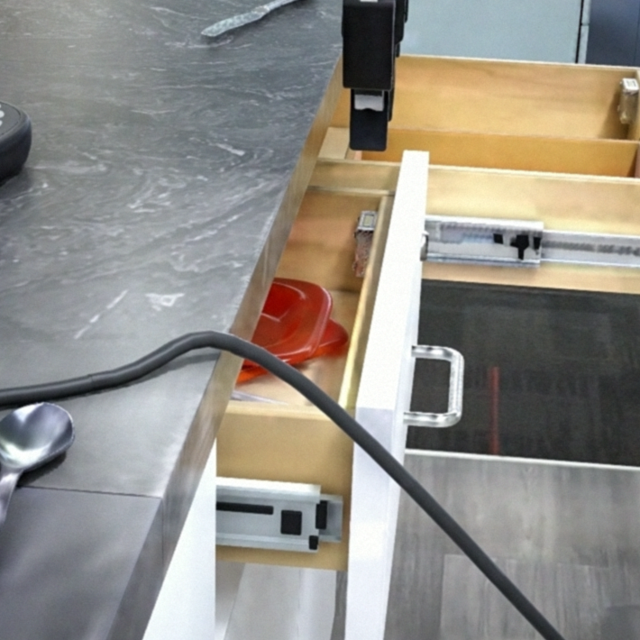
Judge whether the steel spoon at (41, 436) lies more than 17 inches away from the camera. Yep.
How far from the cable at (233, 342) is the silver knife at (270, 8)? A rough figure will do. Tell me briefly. Best guess: 28 inches.
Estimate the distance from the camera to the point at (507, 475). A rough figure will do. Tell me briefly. That's 94 inches.
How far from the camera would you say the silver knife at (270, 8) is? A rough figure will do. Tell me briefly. About 53 inches.
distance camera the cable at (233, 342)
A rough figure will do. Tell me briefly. The cable at (233, 342) sits about 27 inches away.
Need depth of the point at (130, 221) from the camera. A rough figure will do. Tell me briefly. It's 33 inches away.
